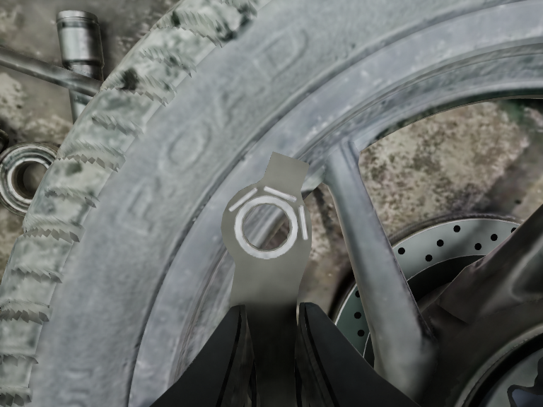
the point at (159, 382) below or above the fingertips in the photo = below
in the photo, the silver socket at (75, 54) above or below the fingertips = above
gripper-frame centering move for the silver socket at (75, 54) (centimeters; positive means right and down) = -11.7, -4.0
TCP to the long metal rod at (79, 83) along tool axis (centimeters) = 19.0
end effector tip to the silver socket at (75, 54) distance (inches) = 9.5
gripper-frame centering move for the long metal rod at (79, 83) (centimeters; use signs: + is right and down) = -11.1, -2.5
